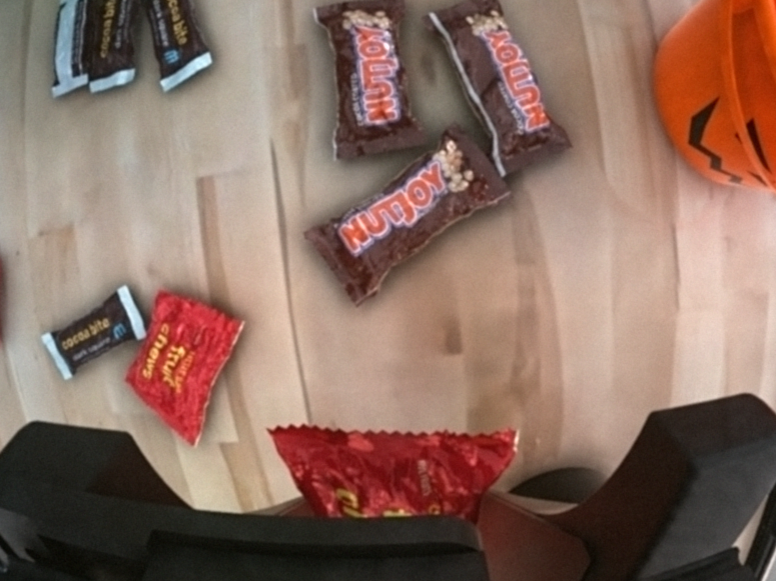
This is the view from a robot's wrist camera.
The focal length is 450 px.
### Would moving the gripper 12 in in its pointing direction leave it still before the brown candy bar at pixel (352,34)?
nope

### move needed by the fingertips to reach the candy bar at pixel (65,55), gripper frame
Roughly is fine.
left 8 in, up 7 in, forward 5 in

### Gripper needs to face the orange pumpkin bucket at pixel (753,77). What's the shift across and up/down? Roughly is fine.
right 6 in, up 6 in

### Based on the wrist camera, what up or down move of the end effector aligns it with the brown candy bar at pixel (352,34)? Roughly is fine.
up 6 in

### Relative to the hand, does the brown candy bar at pixel (352,34) fall on the left or right?
left

### gripper pushed 3.5 in where it points... still short of the orange pumpkin bucket at pixel (753,77)?
nope

